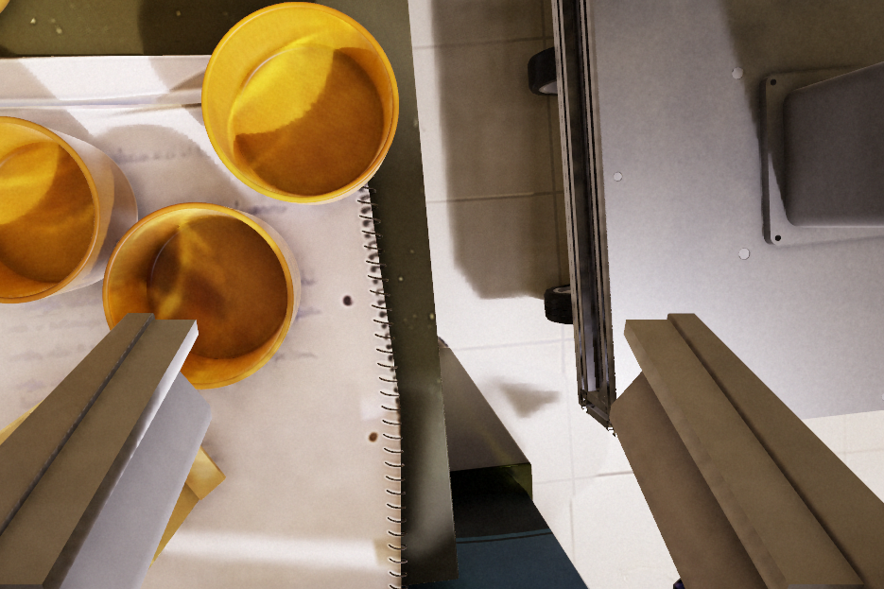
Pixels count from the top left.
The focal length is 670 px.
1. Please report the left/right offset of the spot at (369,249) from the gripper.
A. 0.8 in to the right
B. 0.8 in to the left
B
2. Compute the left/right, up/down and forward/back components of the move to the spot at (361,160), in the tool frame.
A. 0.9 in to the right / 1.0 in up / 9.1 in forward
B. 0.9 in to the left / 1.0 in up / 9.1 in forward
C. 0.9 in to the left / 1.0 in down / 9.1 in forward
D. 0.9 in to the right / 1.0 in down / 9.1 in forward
C
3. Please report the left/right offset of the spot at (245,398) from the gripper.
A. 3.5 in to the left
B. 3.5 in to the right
A
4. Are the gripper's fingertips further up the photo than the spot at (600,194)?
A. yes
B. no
B
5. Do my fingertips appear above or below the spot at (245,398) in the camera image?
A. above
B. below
A
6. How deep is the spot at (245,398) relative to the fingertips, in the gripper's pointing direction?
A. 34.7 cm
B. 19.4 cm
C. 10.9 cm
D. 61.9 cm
B
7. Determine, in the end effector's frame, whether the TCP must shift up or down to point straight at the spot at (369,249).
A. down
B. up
A
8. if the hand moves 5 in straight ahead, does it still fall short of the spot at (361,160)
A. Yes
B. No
A
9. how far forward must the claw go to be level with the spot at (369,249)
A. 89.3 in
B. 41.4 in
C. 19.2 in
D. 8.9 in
D
